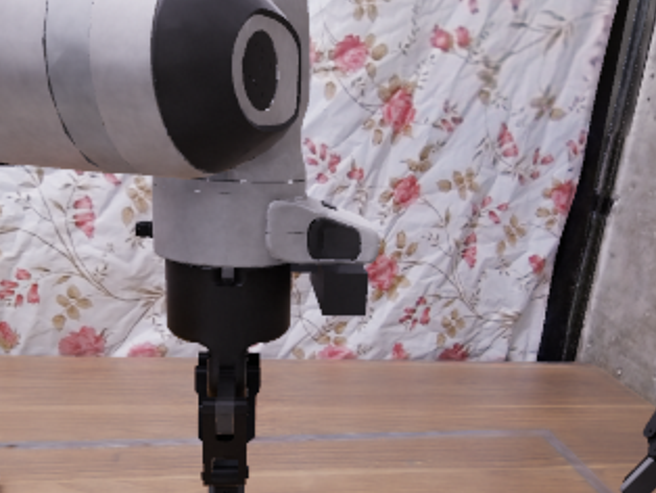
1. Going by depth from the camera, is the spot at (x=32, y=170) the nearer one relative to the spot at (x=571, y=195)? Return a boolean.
true
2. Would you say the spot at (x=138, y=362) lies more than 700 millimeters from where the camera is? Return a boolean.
true
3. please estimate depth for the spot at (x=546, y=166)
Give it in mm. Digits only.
1113
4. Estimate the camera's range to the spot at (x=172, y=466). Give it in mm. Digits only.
731
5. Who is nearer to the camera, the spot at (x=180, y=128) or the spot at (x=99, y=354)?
spot at (x=180, y=128)
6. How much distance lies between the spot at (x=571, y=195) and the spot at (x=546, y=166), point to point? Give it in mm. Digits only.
66
